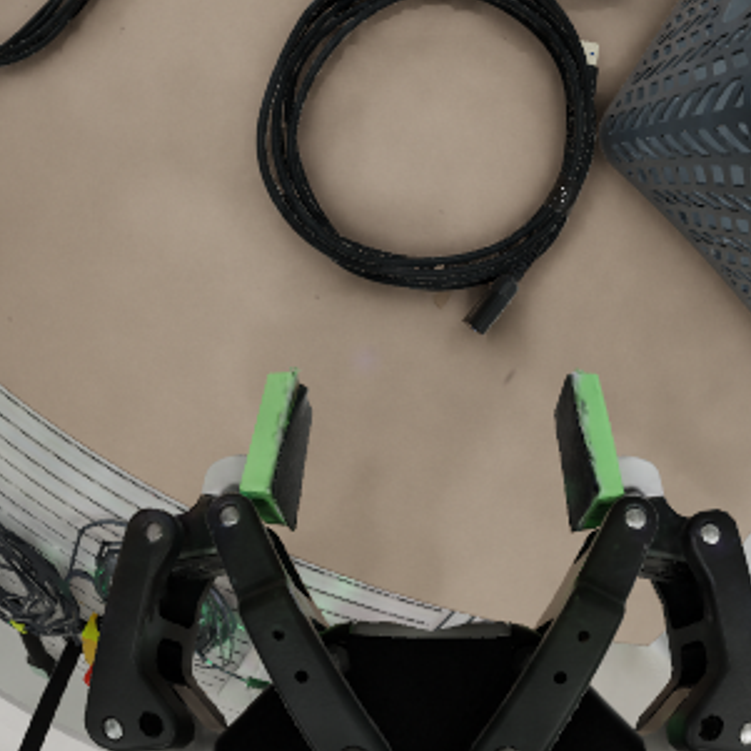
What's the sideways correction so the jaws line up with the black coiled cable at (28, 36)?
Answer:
Close to 8.8 in to the left.
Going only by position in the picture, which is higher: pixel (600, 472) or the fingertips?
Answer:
In the picture, the fingertips appear higher than pixel (600, 472).
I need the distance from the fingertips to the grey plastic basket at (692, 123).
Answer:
It's 5.1 in.
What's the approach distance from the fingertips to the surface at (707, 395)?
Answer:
3.2 in in the pointing direction.
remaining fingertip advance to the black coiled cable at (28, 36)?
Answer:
That'd be 5.2 in.
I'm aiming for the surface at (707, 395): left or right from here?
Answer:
right
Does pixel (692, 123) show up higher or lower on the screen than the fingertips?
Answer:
Pixel (692, 123) is higher in the image.
